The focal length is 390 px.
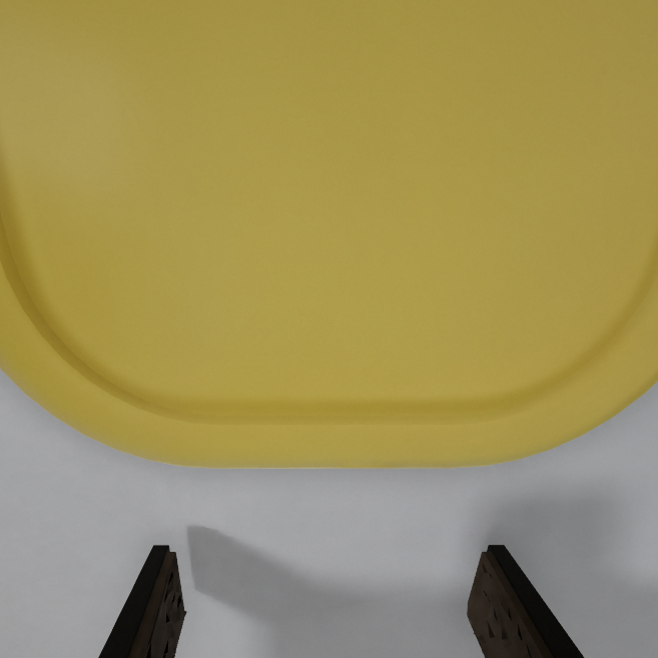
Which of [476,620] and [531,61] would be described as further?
[476,620]

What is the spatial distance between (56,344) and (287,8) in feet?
0.253

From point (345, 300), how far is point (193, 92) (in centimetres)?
4.7

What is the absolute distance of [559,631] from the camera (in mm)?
80

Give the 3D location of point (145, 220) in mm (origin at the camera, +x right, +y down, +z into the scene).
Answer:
(-37, -21, 75)

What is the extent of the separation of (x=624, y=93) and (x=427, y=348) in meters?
0.056

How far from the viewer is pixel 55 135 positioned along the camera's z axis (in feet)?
0.229

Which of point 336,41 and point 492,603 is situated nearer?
point 336,41

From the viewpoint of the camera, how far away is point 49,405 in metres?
0.081

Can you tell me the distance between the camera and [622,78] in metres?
0.079

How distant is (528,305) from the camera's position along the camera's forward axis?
0.293 ft

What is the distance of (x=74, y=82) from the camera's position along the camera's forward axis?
0.068m

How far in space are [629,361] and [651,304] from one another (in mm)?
13

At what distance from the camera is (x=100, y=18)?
0.067 meters

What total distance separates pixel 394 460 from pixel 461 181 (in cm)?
6.3

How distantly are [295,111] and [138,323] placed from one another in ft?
0.171

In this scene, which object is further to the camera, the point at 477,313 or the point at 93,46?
the point at 477,313

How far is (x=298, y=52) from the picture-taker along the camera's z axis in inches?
2.82

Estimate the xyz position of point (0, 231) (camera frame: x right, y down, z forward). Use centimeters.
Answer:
(-6.5, -1.9, 7.2)

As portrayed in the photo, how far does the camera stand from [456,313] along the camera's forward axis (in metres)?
0.088

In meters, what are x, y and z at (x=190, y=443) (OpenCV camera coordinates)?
(-0.034, 0.028, 0.088)
